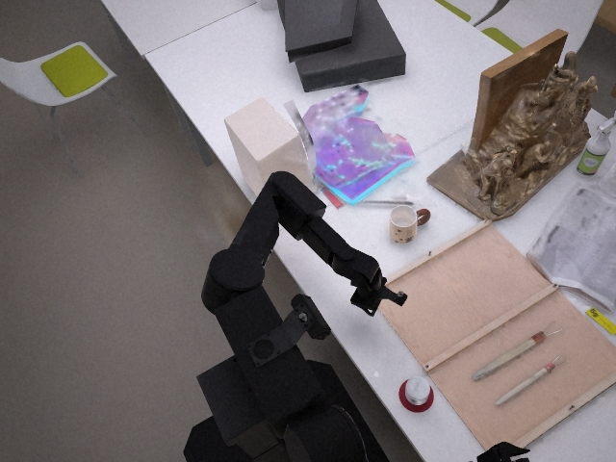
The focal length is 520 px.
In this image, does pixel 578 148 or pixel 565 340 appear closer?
pixel 565 340

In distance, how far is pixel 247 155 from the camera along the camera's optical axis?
5.178 feet

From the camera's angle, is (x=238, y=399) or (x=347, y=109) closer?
(x=238, y=399)

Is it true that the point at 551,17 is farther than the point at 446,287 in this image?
Yes

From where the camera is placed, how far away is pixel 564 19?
239.4 cm

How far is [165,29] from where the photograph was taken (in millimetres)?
2433

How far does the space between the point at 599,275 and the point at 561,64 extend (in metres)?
1.277

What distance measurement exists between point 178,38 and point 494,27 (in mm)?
1531

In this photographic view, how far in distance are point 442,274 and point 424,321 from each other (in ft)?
0.538

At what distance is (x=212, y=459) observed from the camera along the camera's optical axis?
180.7cm

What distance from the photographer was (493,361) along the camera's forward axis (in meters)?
1.386

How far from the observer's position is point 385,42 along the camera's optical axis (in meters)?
2.037

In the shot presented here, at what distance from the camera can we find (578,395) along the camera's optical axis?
1.324m

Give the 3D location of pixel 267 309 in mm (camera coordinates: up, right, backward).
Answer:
(-157, -82, -1039)

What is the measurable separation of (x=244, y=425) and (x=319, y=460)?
215 mm

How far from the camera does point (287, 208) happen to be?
1357mm

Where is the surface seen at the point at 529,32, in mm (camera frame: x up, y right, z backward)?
(965, 1077, -2526)
